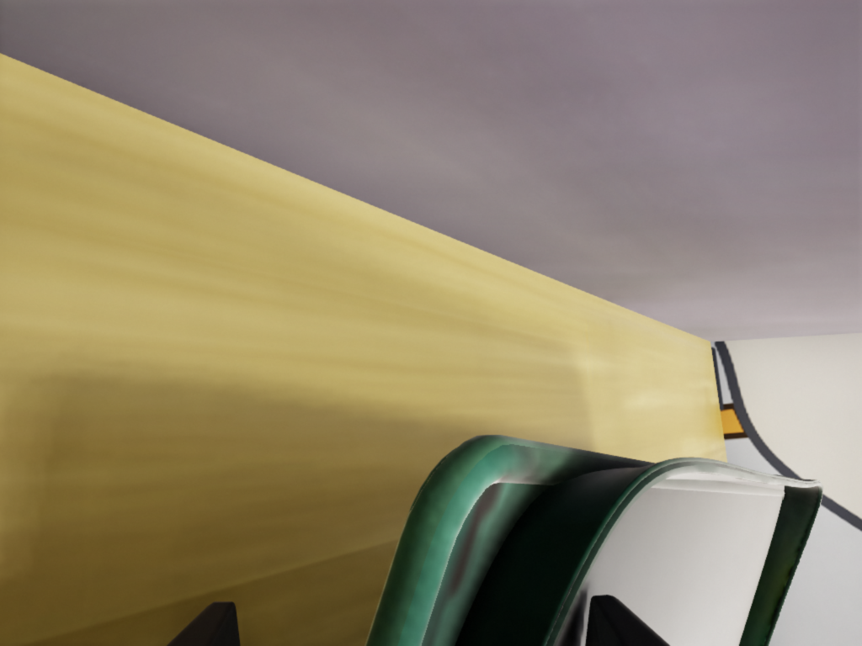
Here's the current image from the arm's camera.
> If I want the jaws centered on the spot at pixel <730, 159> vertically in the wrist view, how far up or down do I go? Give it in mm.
In the eye-in-hand camera, the up/down gap between the gripper's aim and the spot at pixel <730, 159> is 45 millimeters up.
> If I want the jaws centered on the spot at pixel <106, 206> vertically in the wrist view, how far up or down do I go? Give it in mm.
In the eye-in-hand camera, the up/down gap between the gripper's aim and the spot at pixel <106, 206> is 45 millimeters up.
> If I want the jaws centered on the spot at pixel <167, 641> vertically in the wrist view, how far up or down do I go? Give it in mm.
In the eye-in-hand camera, the up/down gap between the gripper's aim and the spot at pixel <167, 641> is 21 millimeters down.
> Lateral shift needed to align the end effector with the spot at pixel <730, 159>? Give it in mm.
To line the gripper up with the spot at pixel <730, 159>, it needs to move 69 millimeters right.
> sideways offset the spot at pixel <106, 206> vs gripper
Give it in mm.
Centering the tool tip on the spot at pixel <106, 206> calls for a sideways translation of 51 millimeters left.
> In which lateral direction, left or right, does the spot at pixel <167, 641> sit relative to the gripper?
To line up with the spot at pixel <167, 641>, the gripper must shift left.
